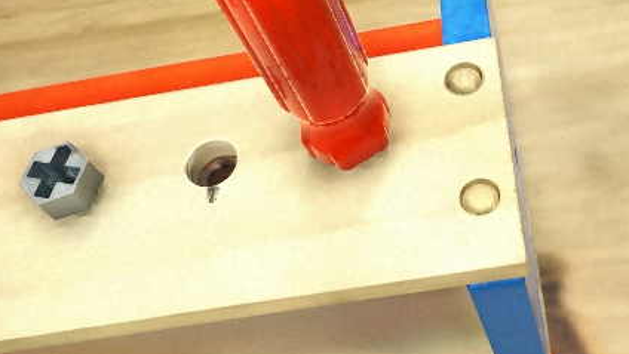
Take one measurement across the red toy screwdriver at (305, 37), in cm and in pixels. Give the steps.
Actual span ≈ 2.5 cm
Endpoints: (253, 63), (350, 15)
Apparent span = √((350 - 253)² + (63 - 15)²) = 108 px
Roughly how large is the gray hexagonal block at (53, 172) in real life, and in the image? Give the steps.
Actual span ≈ 2.2 cm
Endpoints: (34, 153), (89, 208)
Apparent span = √((89 - 34)² + (208 - 153)²) = 78 px
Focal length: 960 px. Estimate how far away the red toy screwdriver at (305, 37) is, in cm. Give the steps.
Distance from the camera = focal length · actual span / apparent span = 960 · 2.5 / 108 = 22.2 cm
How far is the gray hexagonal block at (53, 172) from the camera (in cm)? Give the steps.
Distance from the camera = focal length · actual span / apparent span = 960 · 2.2 / 78 = 27.1 cm
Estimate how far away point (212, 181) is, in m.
0.279
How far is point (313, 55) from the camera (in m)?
0.215
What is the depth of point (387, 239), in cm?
24.6
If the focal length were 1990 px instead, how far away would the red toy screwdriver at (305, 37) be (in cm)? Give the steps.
Distance from the camera = focal length · actual span / apparent span = 1990 · 2.5 / 108 = 46.1 cm
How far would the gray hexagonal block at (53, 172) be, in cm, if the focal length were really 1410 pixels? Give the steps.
Distance from the camera = focal length · actual span / apparent span = 1410 · 2.2 / 78 = 39.8 cm
